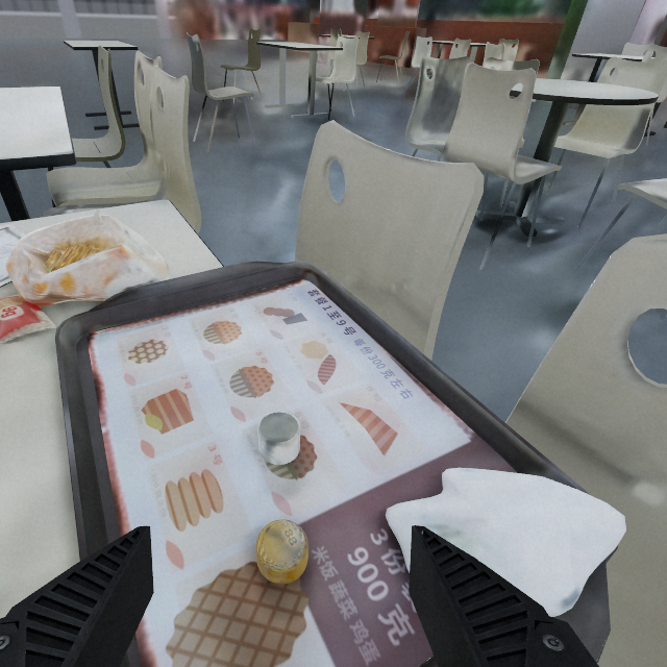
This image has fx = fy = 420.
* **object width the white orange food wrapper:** 162 millimeters.
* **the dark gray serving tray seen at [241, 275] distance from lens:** 486 millimeters.
